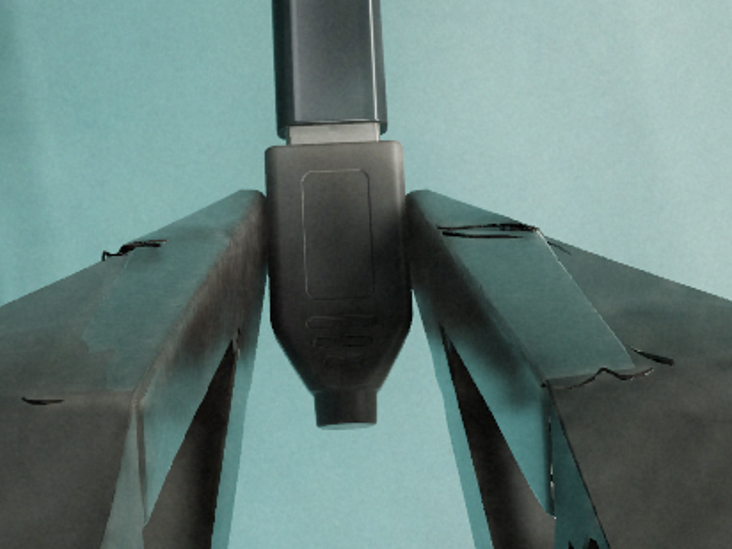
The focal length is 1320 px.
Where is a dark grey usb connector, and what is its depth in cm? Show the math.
Position in the image: (349, 333)
Edges: (333, 142), (347, 429)
Span in pixels = √((347 - 333)² + (429 - 142)²) = 287 px
True span ≈ 3.5 cm
Distance = focal length · true span / span in pixels = 1320 · 3.5 / 287 = 16.1 cm
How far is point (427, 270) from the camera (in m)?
0.153
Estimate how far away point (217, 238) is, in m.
0.140
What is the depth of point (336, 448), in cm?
23.4
